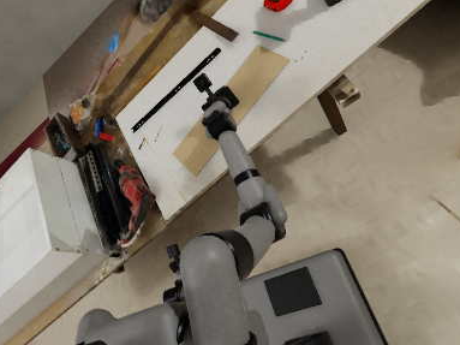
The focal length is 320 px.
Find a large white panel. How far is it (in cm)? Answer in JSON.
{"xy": [322, 61], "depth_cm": 89.6}
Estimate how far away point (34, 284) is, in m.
1.079
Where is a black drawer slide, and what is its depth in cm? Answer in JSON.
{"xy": [171, 94], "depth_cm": 119.1}
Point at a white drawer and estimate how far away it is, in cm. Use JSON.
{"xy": [95, 256], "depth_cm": 112.7}
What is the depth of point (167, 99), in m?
1.193
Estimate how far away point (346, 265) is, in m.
1.330
